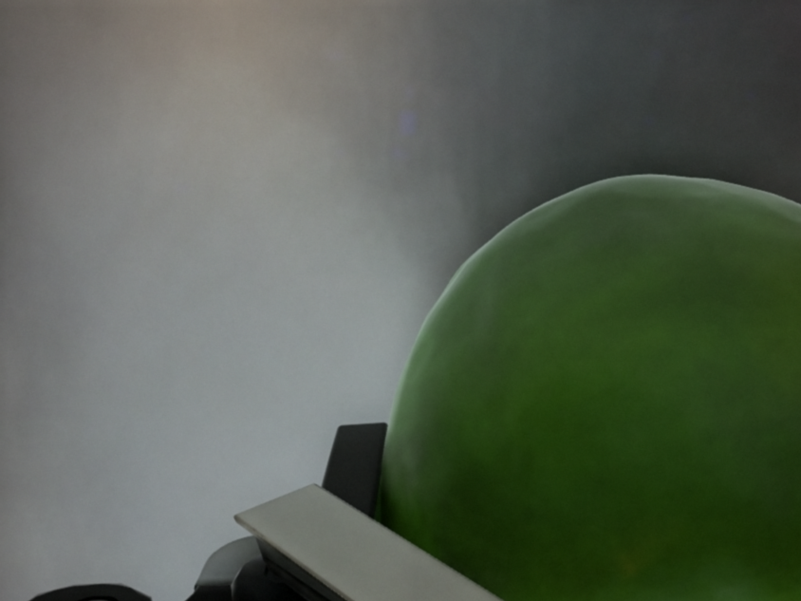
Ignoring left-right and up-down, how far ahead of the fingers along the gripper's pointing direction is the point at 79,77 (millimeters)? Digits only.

20

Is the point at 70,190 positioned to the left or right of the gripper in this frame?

left

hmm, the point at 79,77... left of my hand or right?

left

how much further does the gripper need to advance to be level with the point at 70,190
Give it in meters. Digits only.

0.020

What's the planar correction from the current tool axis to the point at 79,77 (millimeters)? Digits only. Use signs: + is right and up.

-89, 54

